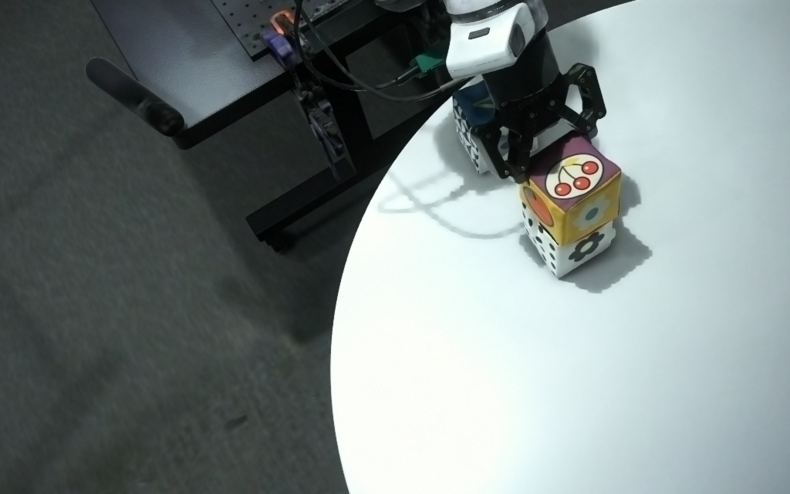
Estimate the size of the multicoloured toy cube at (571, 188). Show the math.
True span ≈ 10.4 cm
Edge pixels: (536, 218), (607, 158)
Span in the image = √((607 - 536)² + (218 - 158)²) = 93 px
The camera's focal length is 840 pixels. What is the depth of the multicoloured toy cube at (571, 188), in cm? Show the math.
Depth = focal length · true span / span in the image = 840 · 10.4 / 93 = 93.9 cm
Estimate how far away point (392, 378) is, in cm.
97.0
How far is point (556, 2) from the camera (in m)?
2.14
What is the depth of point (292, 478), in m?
1.69
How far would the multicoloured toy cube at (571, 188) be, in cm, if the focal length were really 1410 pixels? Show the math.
Depth = focal length · true span / span in the image = 1410 · 10.4 / 93 = 157.7 cm
